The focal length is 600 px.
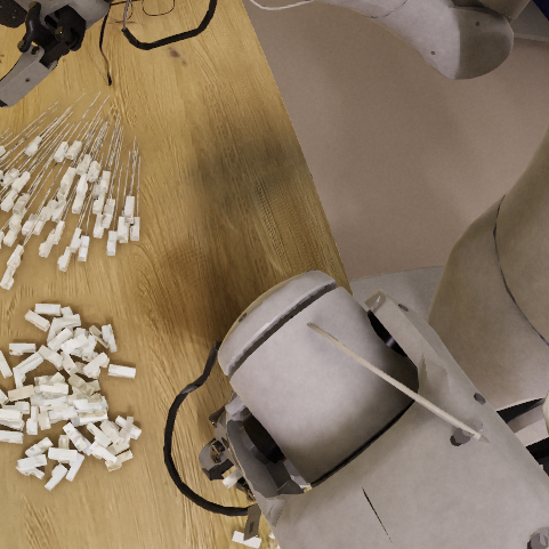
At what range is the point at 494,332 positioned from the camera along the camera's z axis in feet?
1.675

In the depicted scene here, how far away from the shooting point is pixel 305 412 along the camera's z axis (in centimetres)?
25.5

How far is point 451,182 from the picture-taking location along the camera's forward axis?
5.980 feet

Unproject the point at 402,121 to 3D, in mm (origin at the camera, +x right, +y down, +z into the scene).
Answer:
(429, -503, 1905)

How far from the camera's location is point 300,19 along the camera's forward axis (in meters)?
2.064

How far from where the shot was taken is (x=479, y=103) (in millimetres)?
2067

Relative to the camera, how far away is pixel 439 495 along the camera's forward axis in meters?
0.190

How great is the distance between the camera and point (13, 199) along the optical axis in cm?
61.7

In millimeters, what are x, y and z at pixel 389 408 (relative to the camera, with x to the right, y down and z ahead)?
(51, 57, 251)

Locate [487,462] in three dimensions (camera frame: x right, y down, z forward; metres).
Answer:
(0.075, 0.063, 0.191)

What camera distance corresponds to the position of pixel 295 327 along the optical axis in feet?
0.858

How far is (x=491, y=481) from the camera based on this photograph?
0.609 ft
